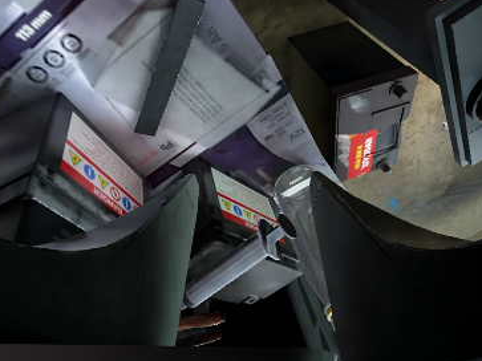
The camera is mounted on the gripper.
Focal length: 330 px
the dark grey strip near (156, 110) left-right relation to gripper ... left
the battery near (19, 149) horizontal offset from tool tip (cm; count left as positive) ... +13.1
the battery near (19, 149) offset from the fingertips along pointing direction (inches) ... 1.2
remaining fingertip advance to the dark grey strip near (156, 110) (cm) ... 9.0
